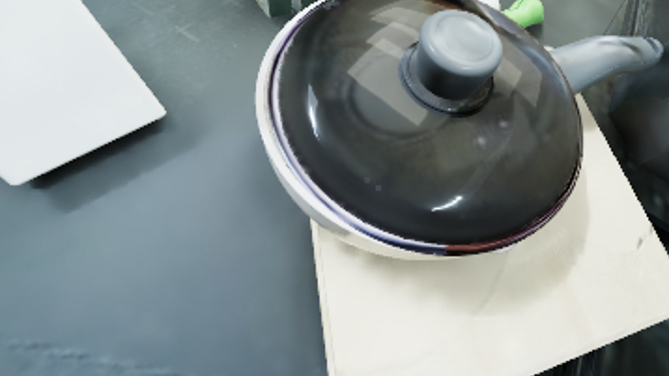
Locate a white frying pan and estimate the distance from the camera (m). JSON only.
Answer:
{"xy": [346, 234], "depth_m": 0.104}

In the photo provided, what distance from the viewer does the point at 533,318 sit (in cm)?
12.1

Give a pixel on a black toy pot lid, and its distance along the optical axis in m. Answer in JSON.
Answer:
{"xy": [359, 83], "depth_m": 0.107}

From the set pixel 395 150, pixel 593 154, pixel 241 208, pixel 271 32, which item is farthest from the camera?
pixel 271 32

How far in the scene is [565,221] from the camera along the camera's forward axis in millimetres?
134

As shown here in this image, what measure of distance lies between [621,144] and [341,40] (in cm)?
27.6

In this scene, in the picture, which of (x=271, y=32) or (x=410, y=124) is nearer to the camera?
(x=410, y=124)

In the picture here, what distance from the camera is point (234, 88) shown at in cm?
28.3

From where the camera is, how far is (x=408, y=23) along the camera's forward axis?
0.116 meters

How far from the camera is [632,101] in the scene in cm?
22.5

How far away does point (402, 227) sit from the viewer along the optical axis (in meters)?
0.096

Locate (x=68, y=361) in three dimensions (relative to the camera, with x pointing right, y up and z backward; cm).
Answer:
(-11.7, -7.8, -22.6)

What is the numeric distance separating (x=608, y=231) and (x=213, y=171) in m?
0.235

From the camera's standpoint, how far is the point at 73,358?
226 millimetres

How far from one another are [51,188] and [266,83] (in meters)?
0.194

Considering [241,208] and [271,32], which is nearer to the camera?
[241,208]

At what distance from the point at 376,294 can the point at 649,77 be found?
0.913 ft

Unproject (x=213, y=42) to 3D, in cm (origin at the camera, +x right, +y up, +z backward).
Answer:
(-8.8, 12.0, -29.8)

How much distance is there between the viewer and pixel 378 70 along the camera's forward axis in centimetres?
10.8
